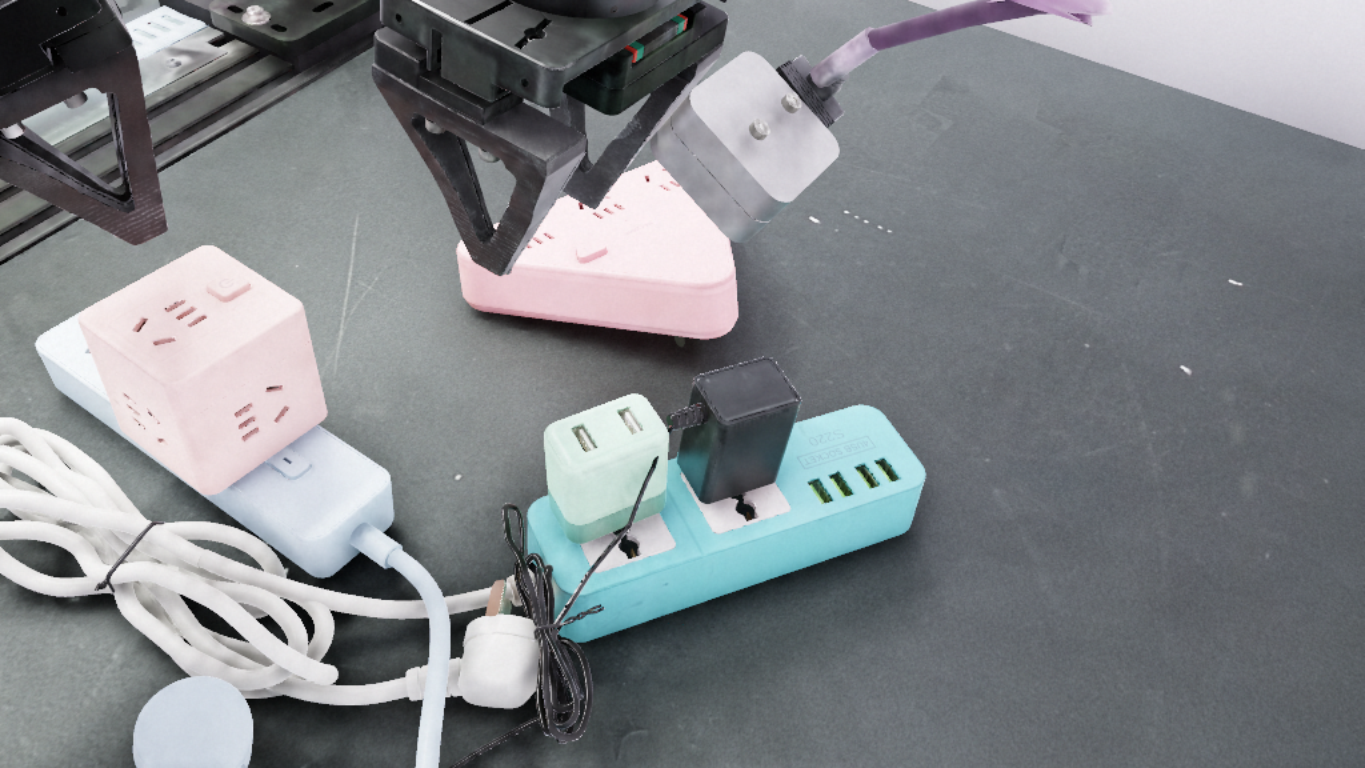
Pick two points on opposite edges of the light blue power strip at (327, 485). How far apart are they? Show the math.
Actual size ≈ 4.8 cm
Endpoints: (280, 551), (355, 449)
Size in pixels = √((355 - 280)² + (551 - 449)²) = 127 px
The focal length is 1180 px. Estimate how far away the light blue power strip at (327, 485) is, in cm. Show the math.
Depth = focal length × actual size / size in pixels = 1180 × 4.8 / 127 = 44.6 cm
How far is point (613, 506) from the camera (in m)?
0.431
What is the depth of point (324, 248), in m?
0.599
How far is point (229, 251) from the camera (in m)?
0.593
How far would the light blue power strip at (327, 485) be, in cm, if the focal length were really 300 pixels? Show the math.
Depth = focal length × actual size / size in pixels = 300 × 4.8 / 127 = 11.3 cm
